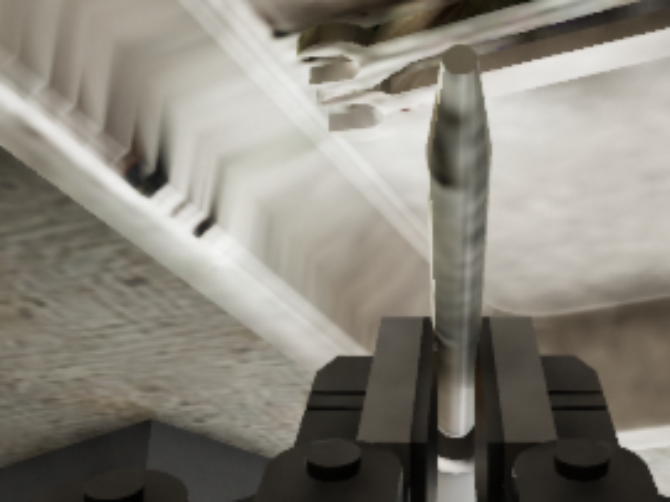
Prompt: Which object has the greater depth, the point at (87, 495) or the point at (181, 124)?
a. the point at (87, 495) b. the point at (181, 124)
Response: b.

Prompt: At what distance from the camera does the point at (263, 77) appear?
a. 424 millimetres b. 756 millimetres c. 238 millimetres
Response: c.

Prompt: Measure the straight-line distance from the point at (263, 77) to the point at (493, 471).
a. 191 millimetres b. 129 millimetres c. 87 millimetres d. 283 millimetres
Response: b.

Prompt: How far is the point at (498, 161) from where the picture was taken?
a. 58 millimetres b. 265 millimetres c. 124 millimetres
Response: b.

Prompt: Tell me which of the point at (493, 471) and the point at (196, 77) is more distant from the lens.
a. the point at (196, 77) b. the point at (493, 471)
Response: a.

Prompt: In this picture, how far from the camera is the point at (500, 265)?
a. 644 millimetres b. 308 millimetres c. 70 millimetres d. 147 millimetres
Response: b.

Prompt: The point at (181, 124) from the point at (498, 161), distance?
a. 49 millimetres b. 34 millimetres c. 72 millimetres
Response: c.

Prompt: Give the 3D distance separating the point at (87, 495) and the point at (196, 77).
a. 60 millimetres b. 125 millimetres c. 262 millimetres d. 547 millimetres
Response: b.

